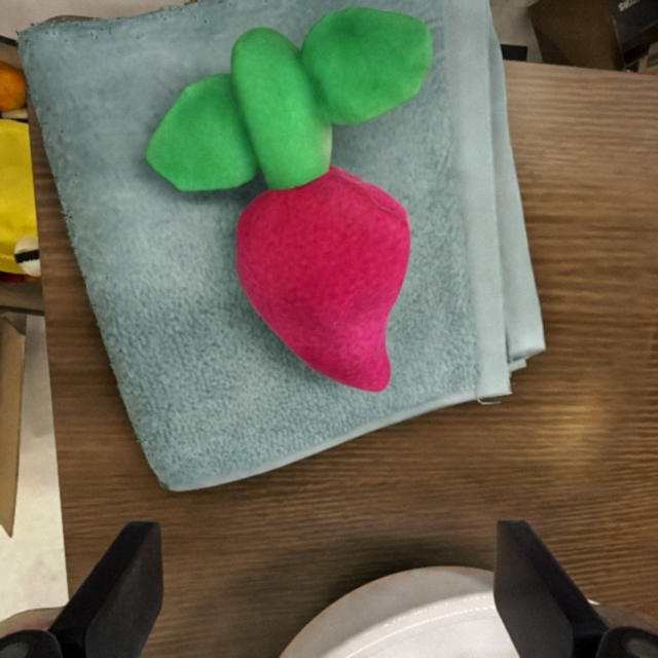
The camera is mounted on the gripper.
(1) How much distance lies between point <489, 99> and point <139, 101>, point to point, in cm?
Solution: It's about 12.1 cm.
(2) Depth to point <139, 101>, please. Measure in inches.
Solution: 6.8 in from the camera.
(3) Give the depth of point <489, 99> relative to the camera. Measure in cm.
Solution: 18.8 cm or so.
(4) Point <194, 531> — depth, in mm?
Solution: Roughly 235 mm from the viewpoint.
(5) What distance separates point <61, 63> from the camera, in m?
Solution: Maybe 0.161 m.
